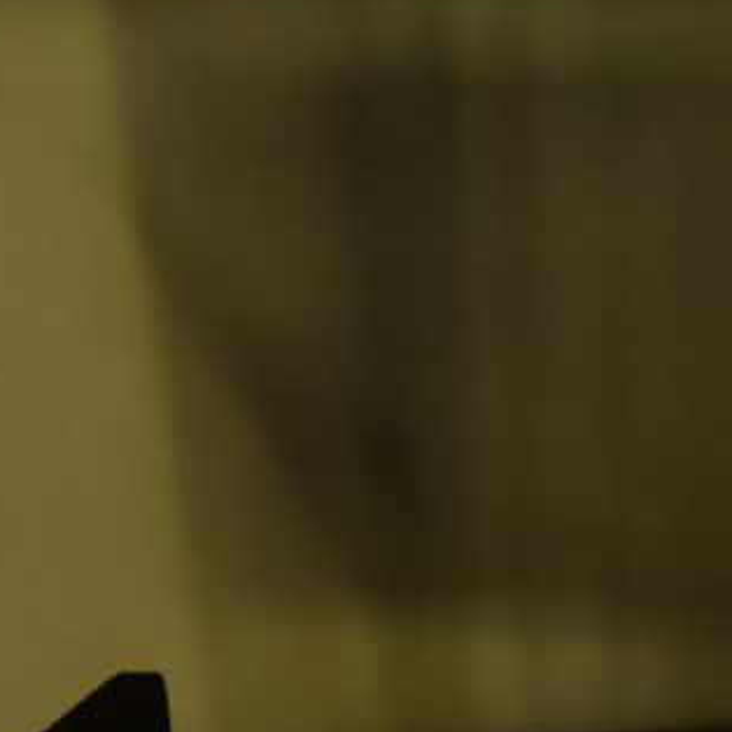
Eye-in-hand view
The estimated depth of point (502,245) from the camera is 20.7 centimetres.
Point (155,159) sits 20.5 centimetres from the camera.
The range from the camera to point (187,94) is 20.1 centimetres.
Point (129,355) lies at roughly 21.8 centimetres from the camera.
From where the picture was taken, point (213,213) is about 20.8 centimetres away.
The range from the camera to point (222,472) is 22.6 centimetres.
